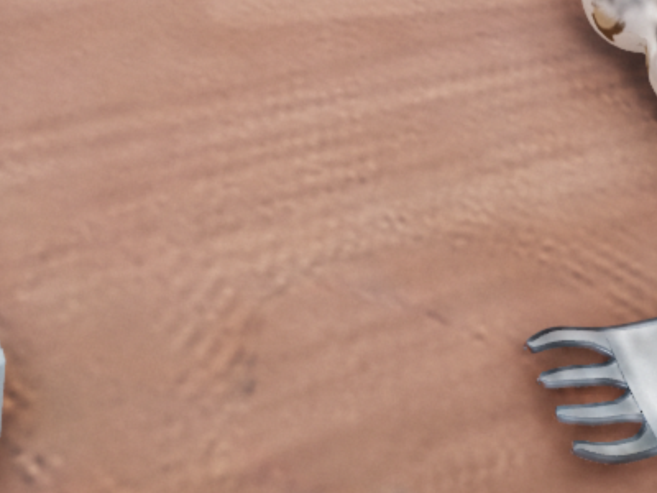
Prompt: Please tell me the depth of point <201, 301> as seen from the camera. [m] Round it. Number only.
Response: 0.20

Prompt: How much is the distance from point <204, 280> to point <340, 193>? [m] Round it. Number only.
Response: 0.04

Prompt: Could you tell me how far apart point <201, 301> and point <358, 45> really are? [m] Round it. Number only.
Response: 0.08

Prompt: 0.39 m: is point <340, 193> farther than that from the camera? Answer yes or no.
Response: No

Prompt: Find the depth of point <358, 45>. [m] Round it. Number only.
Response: 0.25

